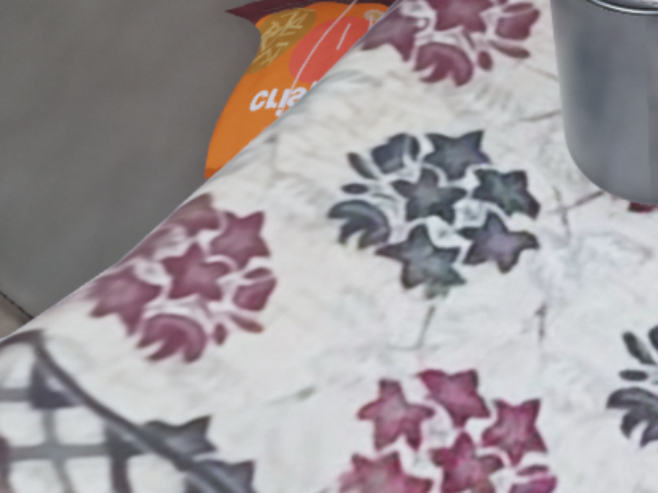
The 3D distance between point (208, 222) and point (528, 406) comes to 8 inches.
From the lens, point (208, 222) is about 46 inches away.
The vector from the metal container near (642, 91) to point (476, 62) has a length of 6 inches.
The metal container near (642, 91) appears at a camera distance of 41 inches.
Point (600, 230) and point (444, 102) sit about 4 inches from each other.
